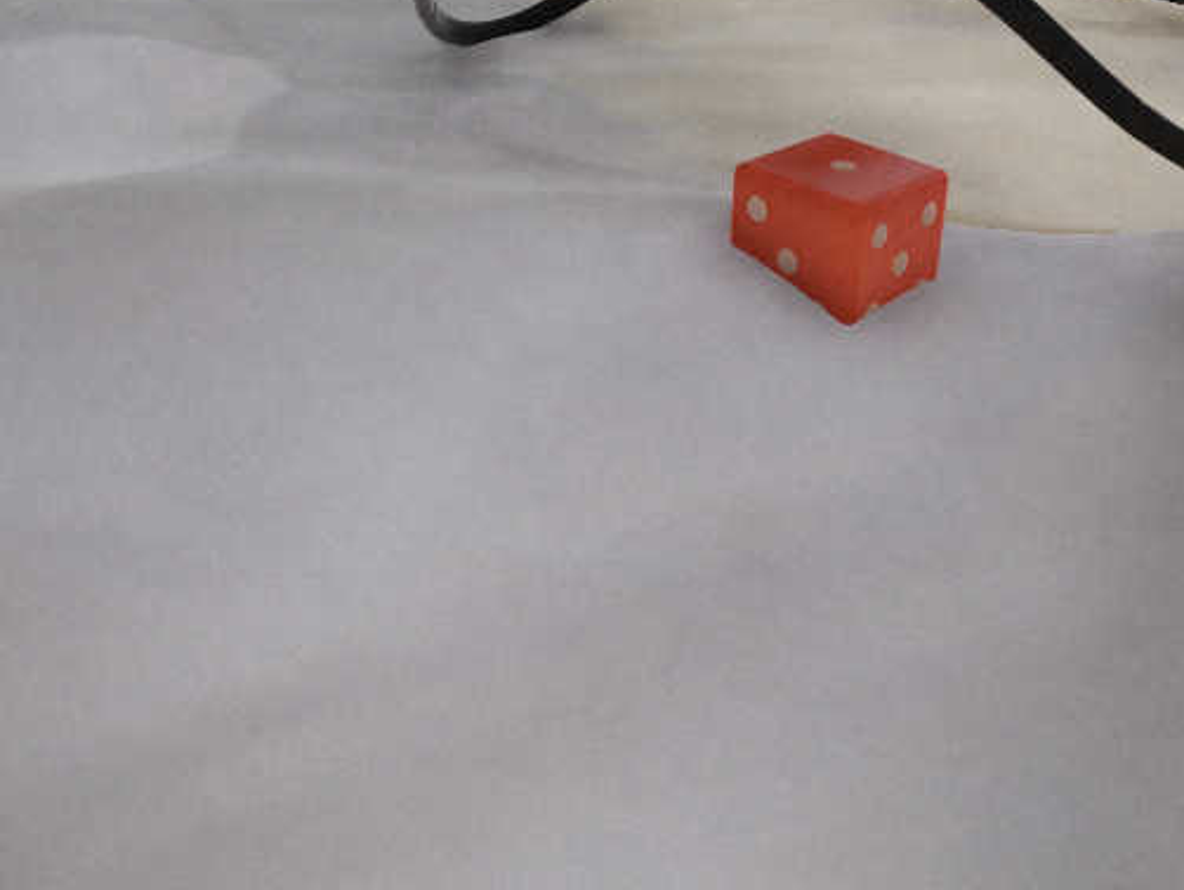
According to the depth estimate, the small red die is 14.8 cm from the camera.
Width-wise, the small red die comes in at 2.2 cm.
